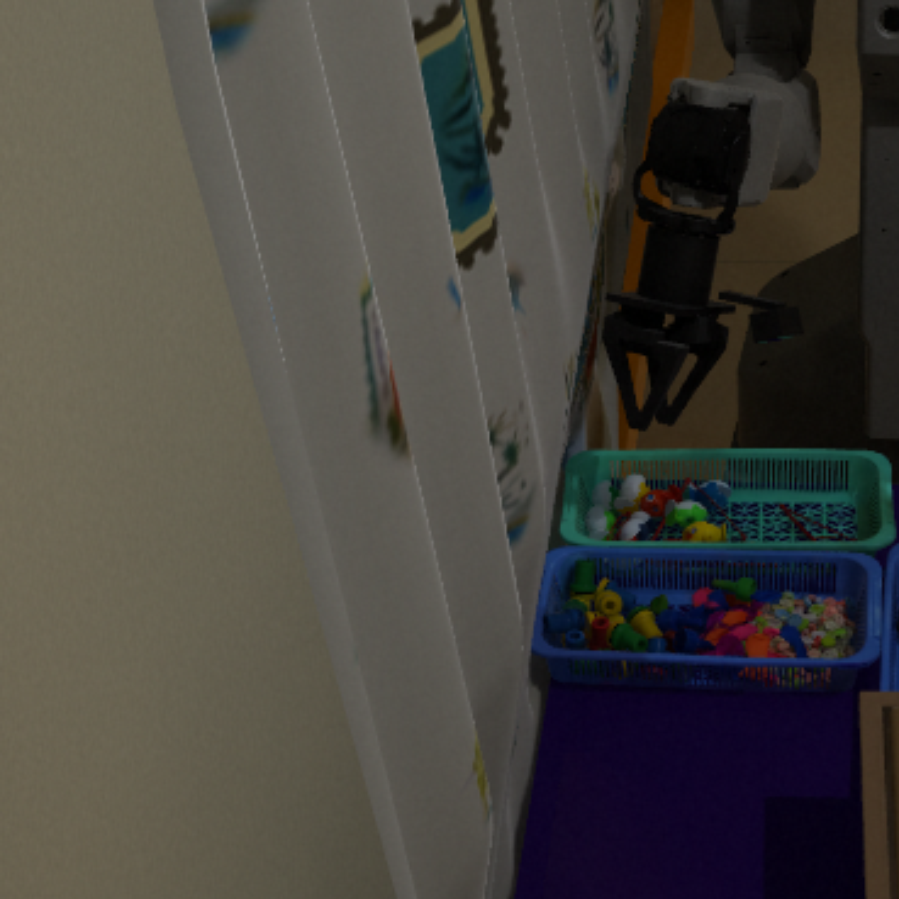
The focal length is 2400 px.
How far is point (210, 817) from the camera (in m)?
1.250
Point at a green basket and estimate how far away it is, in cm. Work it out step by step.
Pixel: (870, 464)
Edge pixels: (563, 492), (893, 504)
Size in the image = sqrt((893 - 563)^2 + (504 - 492)^2) = 330 px
True size ≈ 27.9 cm
Distance from the camera = focal length * true size / size in the image = 2400 * 27.9 / 330 = 202.9 cm
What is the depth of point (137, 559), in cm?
111.2
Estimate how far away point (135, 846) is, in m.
1.117
